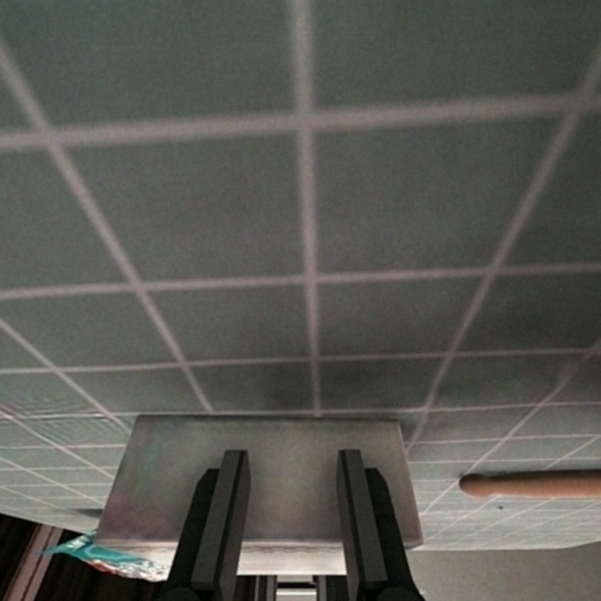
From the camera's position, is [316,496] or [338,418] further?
[338,418]

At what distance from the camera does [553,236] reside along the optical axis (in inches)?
2.94

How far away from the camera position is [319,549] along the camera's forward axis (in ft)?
0.398

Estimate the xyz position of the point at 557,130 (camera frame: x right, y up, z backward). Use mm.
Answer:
(46, 30, -58)

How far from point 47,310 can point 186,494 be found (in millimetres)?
81

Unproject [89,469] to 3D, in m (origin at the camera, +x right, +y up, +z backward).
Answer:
(-0.133, -0.106, -0.204)

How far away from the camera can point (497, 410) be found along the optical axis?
5.43 inches

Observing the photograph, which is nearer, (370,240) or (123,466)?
(370,240)

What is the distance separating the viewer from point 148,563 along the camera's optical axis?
0.929ft

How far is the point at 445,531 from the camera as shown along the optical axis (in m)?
0.393

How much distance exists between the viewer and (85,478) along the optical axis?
22.0cm

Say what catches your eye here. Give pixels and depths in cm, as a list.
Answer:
- wooden drumstick (539, 485): 19.8 cm

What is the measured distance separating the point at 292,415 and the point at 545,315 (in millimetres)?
100

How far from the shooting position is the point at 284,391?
0.421ft

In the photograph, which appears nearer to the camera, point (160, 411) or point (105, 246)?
point (105, 246)

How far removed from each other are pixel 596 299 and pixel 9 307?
164 mm

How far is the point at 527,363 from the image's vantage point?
115 mm

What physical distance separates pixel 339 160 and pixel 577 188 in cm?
4.9
